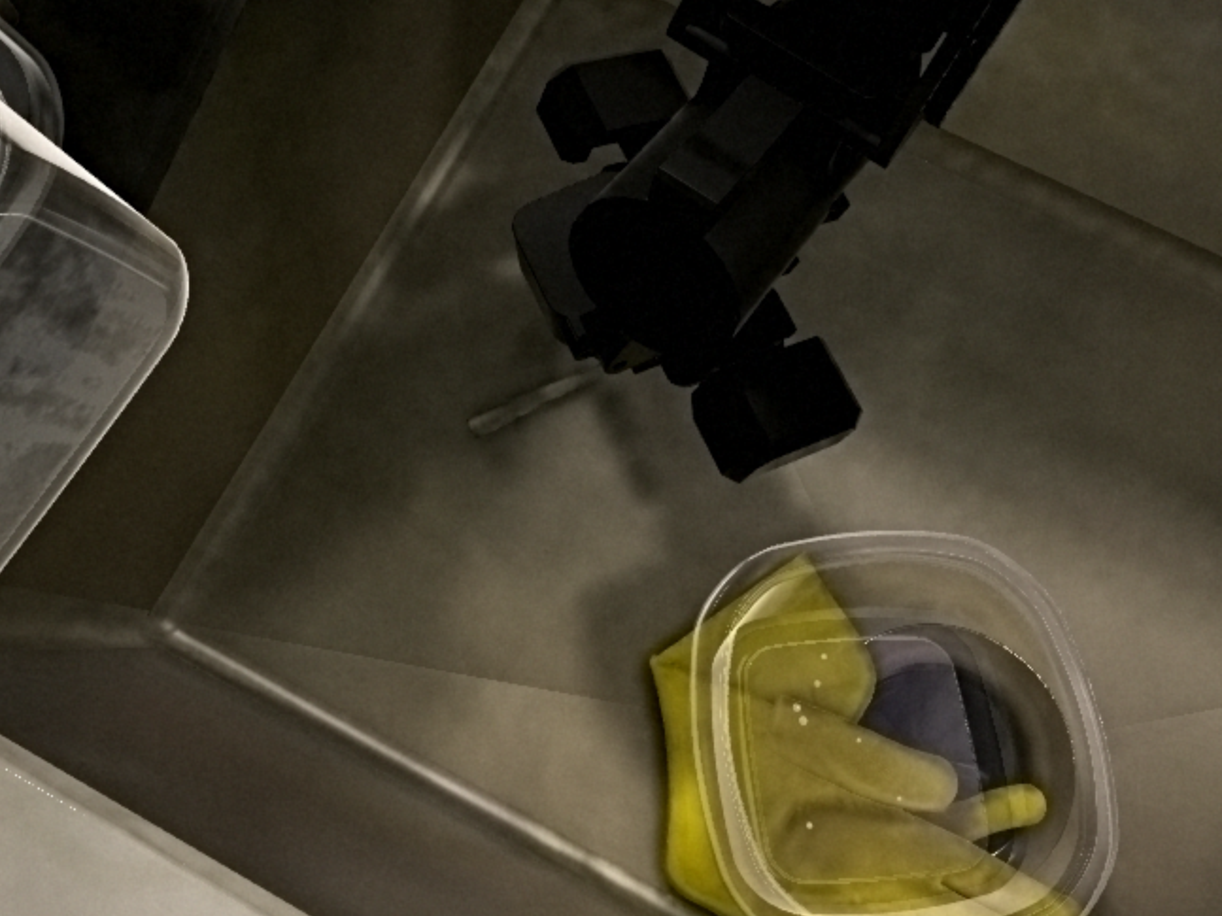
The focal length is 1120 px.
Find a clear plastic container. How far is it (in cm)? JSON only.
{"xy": [820, 750], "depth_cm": 49.6}
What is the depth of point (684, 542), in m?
0.537
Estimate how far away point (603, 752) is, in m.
0.514
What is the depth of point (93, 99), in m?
0.324
